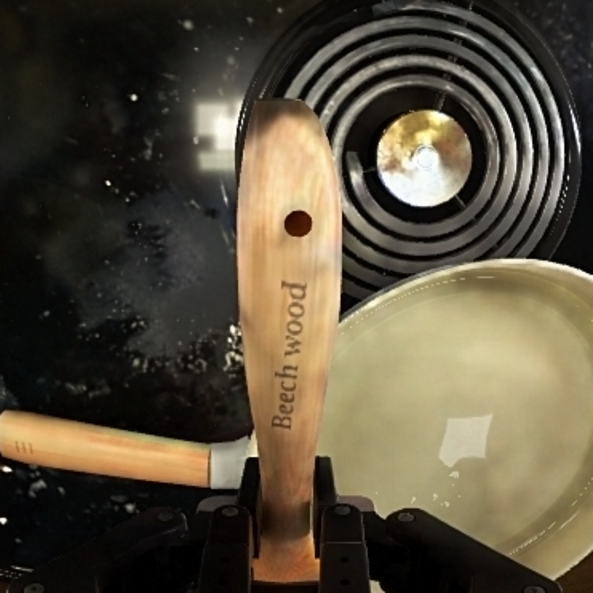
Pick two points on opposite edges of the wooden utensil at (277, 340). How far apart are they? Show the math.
Physical size ≈ 2.1 cm
Endpoints: (241, 340), (335, 340)
Size in pixels = 335 - 241 = 94 px
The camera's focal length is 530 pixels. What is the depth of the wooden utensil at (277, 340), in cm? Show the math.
Depth = focal length * physical size / size in pixels = 530 * 2.1 / 94 = 11.8 cm
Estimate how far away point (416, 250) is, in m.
0.316
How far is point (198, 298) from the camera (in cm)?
32.8
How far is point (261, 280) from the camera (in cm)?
10.9
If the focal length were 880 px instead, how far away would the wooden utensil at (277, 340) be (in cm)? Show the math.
Depth = focal length * physical size / size in pixels = 880 * 2.1 / 94 = 19.7 cm
